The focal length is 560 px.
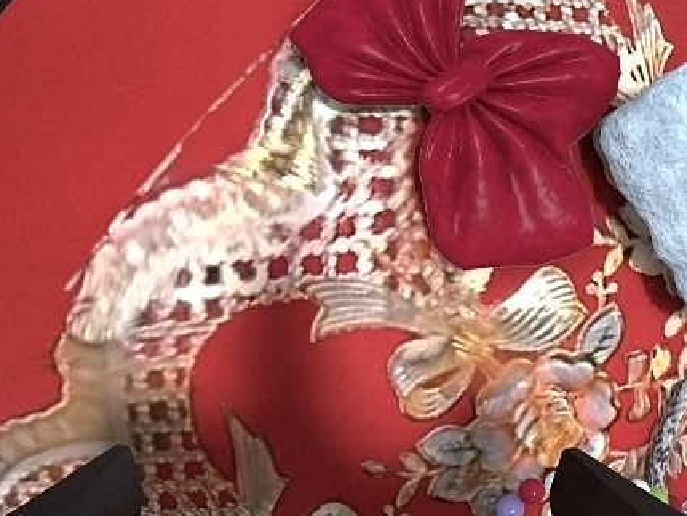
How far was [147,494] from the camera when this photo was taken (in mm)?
174

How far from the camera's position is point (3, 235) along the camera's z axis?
17.6cm

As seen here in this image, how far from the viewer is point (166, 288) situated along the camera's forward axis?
0.176 m

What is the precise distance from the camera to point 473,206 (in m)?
0.166

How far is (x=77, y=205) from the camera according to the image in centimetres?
17.7

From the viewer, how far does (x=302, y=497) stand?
0.175m

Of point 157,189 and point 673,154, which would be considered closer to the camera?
point 673,154

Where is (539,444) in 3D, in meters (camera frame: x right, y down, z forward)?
(0.068, 0.063, 0.177)

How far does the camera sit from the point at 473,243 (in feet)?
0.550

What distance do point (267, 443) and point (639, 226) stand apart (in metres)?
0.149

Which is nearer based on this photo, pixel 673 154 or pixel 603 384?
pixel 673 154

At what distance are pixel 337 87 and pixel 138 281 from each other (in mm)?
89

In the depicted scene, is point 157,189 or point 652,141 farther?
point 157,189

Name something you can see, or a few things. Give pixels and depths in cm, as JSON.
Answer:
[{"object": "dark red bow", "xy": [377, 26], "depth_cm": 16.7}]

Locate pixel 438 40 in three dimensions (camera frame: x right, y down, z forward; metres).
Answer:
(0.029, -0.070, 0.168)

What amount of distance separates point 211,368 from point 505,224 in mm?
104

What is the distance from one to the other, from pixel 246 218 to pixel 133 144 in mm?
47

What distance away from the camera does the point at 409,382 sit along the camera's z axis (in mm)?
177
